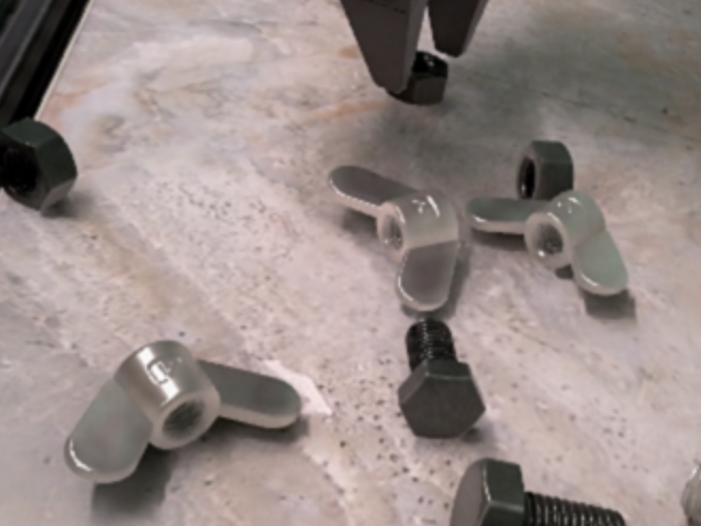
The distance between the lens and the black fastener @ column 13, row 158 is 0.30 m.
The camera sees the silver fastener @ column 169, row 397 at a depth of 0.23 m.
The range from the camera to point column 508, row 207 is 0.32 m.
From the lens, point column 56, row 54 is about 0.41 m away.
Between point column 33, row 179 and point column 390, row 54, the one that lies farther from the camera is point column 390, row 54.
